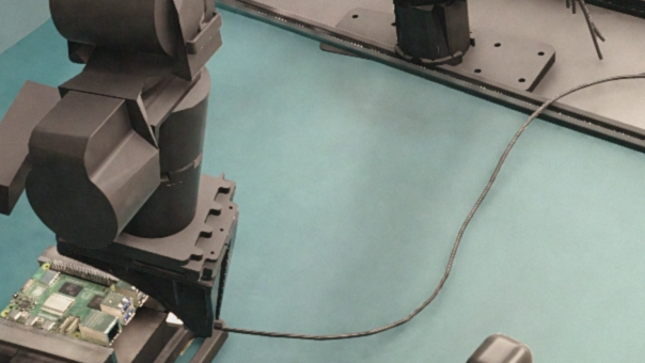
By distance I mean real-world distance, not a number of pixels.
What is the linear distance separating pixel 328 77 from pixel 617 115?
248 mm

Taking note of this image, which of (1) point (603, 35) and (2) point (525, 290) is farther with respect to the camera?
(1) point (603, 35)

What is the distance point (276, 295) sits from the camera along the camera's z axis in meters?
1.002

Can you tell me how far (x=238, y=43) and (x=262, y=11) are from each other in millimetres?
45

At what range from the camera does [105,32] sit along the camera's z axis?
731 mm

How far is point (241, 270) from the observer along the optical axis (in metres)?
1.027

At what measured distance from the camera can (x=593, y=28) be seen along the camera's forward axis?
1.157 m

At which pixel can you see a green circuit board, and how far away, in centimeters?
[93,311], 91.6 centimeters

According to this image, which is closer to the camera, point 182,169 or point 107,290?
point 182,169

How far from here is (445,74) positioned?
1161 millimetres

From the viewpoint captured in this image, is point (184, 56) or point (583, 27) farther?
point (583, 27)

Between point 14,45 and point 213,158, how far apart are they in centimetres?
28.8

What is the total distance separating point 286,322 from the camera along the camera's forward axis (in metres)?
0.979

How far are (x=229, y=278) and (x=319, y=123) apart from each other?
0.617ft

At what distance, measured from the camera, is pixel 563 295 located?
0.963 metres

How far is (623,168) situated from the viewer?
1.048m

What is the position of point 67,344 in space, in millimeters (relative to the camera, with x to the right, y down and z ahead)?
(-167, 107, 911)

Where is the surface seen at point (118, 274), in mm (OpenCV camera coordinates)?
(-127, 58, 863)
